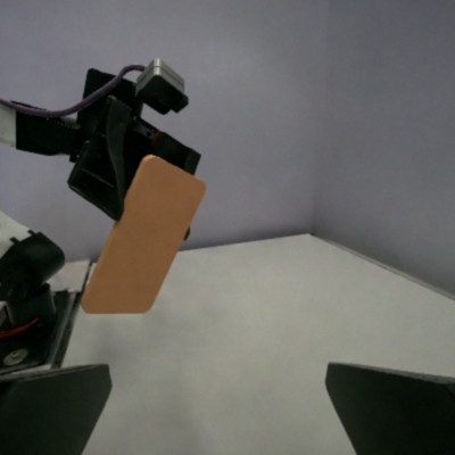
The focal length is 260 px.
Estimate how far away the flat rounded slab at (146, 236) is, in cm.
25.8
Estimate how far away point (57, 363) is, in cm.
39.7
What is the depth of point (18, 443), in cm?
5.9
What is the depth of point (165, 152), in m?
0.318
